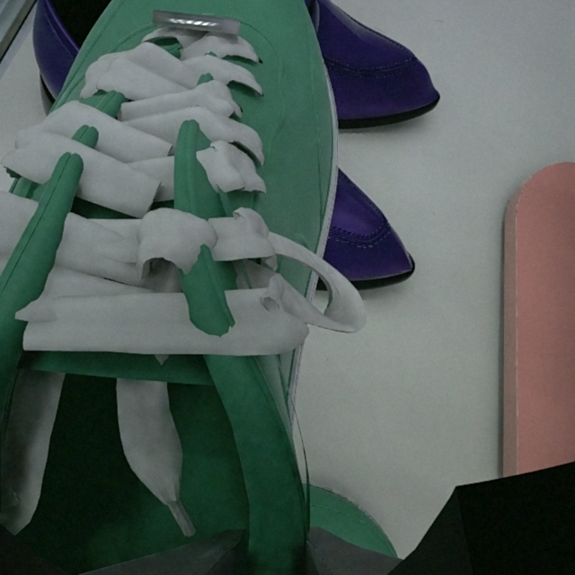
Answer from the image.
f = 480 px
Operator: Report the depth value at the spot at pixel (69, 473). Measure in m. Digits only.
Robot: 0.123
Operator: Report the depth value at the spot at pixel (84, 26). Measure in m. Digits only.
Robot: 0.330
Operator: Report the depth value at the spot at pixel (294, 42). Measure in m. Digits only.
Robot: 0.150
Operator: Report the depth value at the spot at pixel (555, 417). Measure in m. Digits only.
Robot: 0.365
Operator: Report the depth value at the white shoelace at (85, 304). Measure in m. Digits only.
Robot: 0.062
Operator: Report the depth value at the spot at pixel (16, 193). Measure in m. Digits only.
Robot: 0.078
